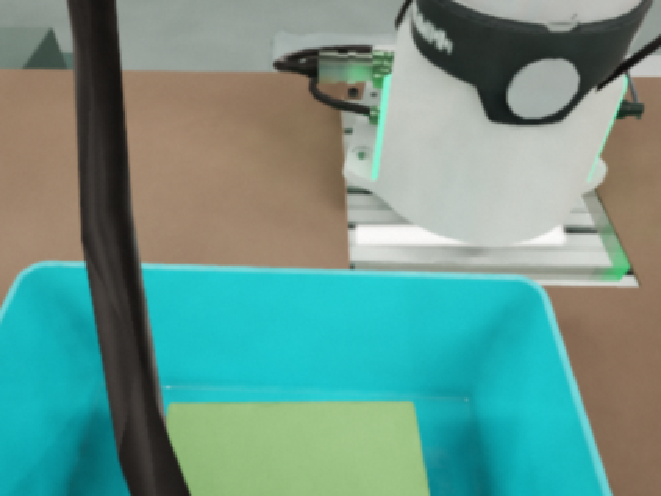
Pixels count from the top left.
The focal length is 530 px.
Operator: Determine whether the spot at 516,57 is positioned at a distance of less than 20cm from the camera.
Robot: No.
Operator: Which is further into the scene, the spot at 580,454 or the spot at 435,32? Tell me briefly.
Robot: The spot at 435,32, it's more distant.
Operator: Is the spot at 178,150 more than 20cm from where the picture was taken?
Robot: Yes.
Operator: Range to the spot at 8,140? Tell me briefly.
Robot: 46.7cm, roughly.
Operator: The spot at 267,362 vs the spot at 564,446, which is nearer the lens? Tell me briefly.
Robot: Pretty sure it's the spot at 564,446.
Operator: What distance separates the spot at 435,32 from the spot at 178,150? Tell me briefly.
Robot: The distance is about 26.0cm.
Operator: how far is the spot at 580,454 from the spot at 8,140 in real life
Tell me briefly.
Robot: Estimated: 50.1cm.
